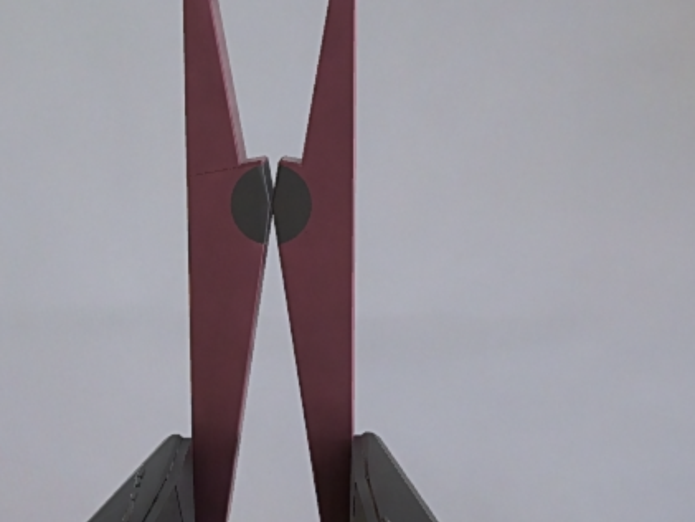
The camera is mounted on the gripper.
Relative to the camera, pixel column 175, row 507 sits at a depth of 12.5cm.
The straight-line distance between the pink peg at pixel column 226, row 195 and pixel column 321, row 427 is 2.8cm.
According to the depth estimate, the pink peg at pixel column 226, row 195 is 13.8cm from the camera.
